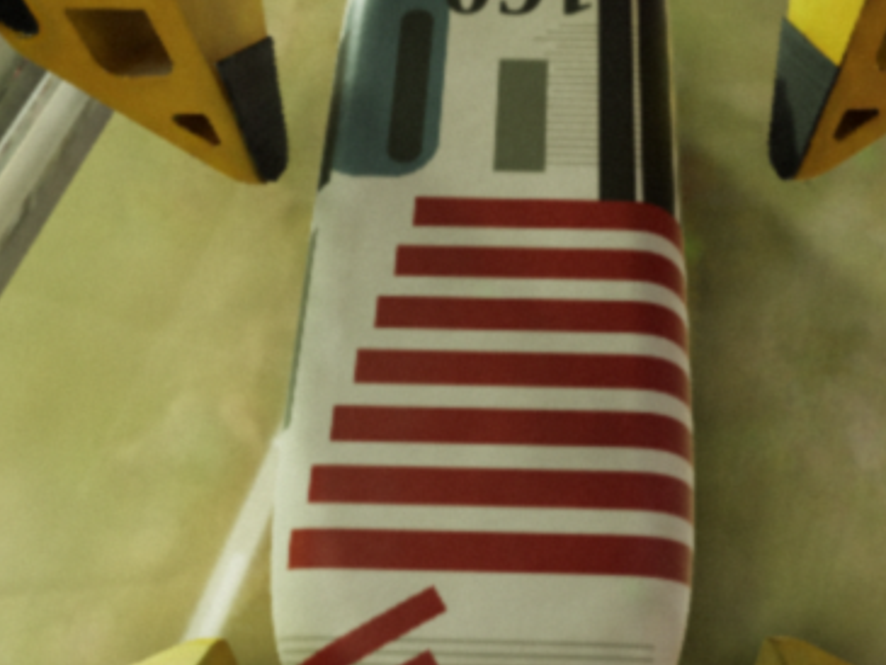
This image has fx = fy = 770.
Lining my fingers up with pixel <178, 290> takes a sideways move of 7 cm left.
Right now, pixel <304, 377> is 5 cm from the gripper tips.
